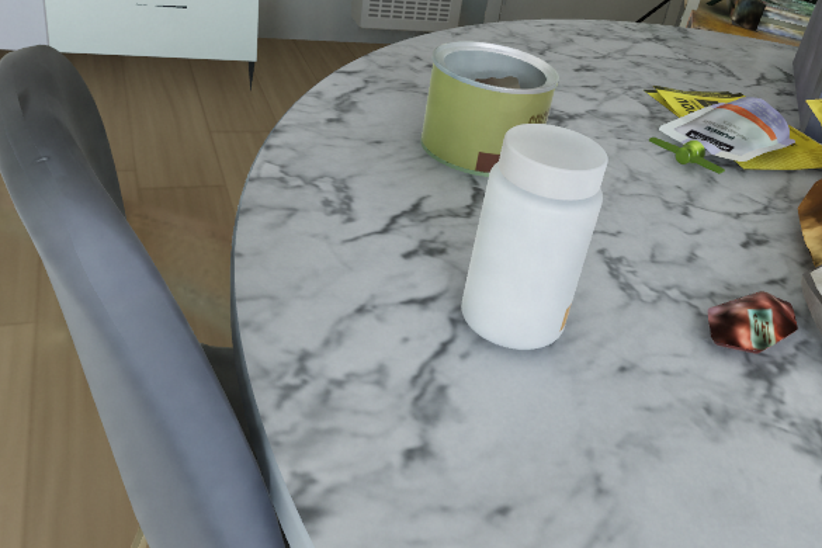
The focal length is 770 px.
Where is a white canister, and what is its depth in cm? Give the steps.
Location: (533, 238)
Endpoints: (473, 247), (580, 274)
Span in pixels = sqrt((580 - 473)**2 + (274 - 247)**2) = 110 px
Real span ~ 5.0 cm
Depth = focal length * real span / span in pixels = 770 * 5.0 / 110 = 35.0 cm
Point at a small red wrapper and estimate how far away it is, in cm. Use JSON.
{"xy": [766, 325], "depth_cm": 40.3}
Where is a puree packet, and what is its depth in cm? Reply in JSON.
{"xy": [735, 127], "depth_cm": 62.6}
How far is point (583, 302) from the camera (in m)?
0.407
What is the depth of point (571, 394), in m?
0.344
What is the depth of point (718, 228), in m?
0.511
